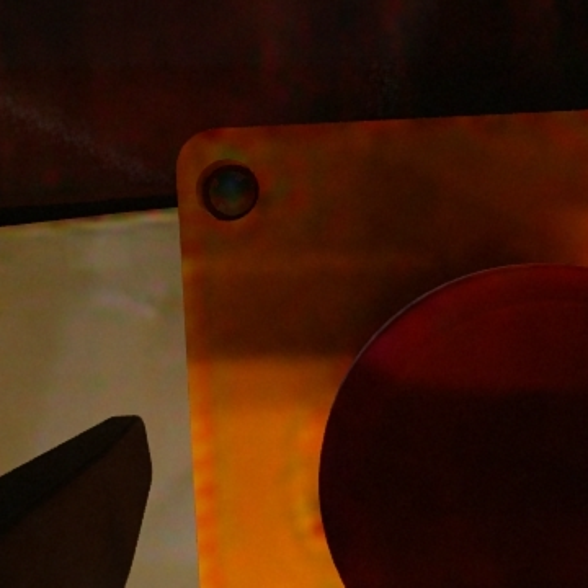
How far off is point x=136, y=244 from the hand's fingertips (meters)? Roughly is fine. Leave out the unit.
0.10
